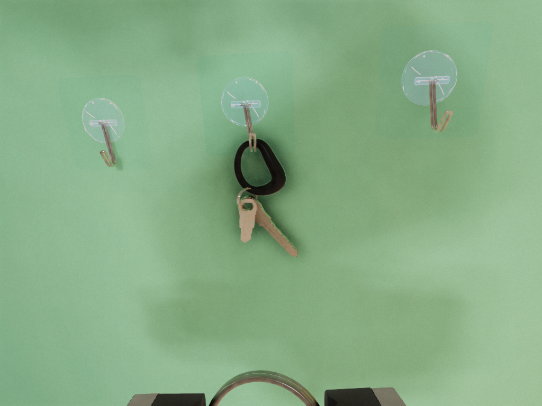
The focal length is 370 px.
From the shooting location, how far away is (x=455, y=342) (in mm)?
237

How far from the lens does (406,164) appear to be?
205mm

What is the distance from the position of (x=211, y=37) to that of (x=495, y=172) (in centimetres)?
16.8

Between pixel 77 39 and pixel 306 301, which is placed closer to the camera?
pixel 77 39

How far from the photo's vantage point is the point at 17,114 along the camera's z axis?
228 millimetres

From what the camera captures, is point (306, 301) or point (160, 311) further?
point (160, 311)

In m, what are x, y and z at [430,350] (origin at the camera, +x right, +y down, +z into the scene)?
(0.104, 0.096, 0.242)

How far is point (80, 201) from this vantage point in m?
0.242

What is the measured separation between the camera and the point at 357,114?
0.655ft

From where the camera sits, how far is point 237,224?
231mm

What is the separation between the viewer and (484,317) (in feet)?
0.750

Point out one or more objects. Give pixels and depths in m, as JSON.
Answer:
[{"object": "keys", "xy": [266, 221], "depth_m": 0.219}]

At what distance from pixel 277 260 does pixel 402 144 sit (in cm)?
10.2

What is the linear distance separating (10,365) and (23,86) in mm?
227

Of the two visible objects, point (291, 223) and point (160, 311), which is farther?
point (160, 311)

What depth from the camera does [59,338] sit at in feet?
0.936

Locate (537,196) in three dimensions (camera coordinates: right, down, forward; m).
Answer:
(0.144, -0.004, 0.200)

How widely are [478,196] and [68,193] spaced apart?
0.248m
